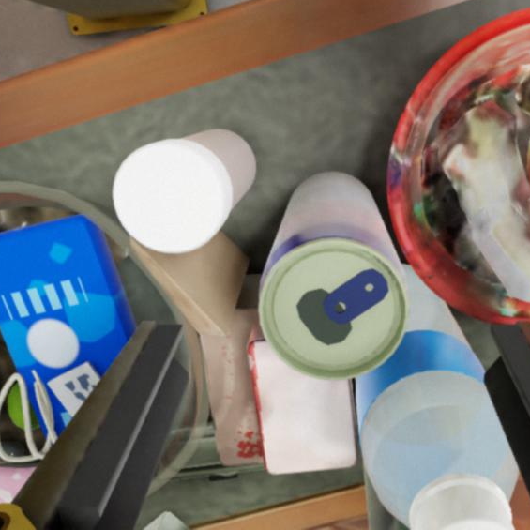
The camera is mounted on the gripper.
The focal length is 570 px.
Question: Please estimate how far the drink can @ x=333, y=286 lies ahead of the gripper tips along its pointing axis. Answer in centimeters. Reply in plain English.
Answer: The approach-axis offset between the TCP and the drink can @ x=333, y=286 is 2.1 centimeters.

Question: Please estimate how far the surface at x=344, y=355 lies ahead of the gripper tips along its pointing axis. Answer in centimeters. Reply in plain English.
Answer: The approach-axis offset between the TCP and the surface at x=344, y=355 is 1.7 centimeters.

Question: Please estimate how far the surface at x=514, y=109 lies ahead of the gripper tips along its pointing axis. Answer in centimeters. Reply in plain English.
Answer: The approach-axis offset between the TCP and the surface at x=514, y=109 is 15.8 centimeters.

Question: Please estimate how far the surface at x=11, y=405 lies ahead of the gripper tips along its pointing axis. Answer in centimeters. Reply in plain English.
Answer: The approach-axis offset between the TCP and the surface at x=11, y=405 is 10.9 centimeters.

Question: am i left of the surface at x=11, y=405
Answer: no

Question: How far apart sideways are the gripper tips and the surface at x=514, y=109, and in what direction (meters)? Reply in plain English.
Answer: The left-right offset of the surface at x=514, y=109 with respect to the end effector is 0.099 meters to the right.

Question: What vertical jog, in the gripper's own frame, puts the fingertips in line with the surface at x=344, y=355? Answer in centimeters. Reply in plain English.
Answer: The up/down offset of the surface at x=344, y=355 from the tool axis, in the gripper's own frame, is 2.4 centimeters down.

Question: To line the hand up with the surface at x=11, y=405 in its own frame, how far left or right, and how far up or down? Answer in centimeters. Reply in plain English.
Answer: The sideways and vertical offset from the gripper's axis to the surface at x=11, y=405 is 19.0 centimeters to the left and 12.0 centimeters down.

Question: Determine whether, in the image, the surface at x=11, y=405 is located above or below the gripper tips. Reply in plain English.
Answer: The surface at x=11, y=405 appears below the gripper tips in the image.

